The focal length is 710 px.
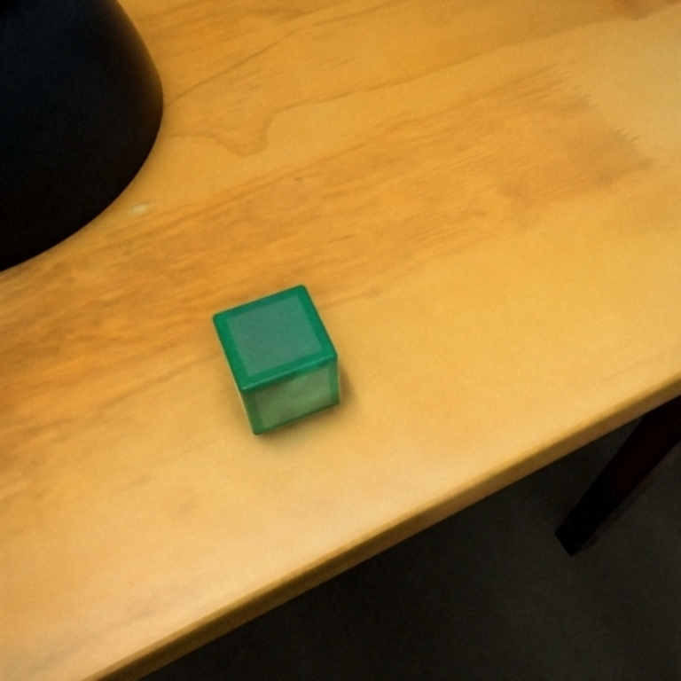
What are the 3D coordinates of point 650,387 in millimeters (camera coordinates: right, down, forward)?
(95, 15, 218)

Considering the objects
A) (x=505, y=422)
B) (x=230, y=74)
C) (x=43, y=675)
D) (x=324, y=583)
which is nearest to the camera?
(x=43, y=675)

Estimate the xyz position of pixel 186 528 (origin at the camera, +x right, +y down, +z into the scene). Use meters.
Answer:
(-0.043, 0.053, 0.198)

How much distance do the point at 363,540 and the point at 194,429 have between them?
0.199ft

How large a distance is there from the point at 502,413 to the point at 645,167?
121 mm

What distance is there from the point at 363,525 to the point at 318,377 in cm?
4.3

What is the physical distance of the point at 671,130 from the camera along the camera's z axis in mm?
276

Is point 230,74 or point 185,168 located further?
point 230,74

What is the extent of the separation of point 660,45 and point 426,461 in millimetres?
220

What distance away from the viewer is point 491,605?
884mm

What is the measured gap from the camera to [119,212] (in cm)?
26.2

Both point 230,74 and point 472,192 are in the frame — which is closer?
point 472,192

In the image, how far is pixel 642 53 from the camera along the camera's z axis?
11.88 inches

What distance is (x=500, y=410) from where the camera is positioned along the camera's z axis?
0.215 m

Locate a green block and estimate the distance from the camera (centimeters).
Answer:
(262, 356), 19.2 centimeters

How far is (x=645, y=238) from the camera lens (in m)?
0.248

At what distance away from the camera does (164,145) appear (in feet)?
0.920

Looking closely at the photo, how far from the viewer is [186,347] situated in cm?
23.0
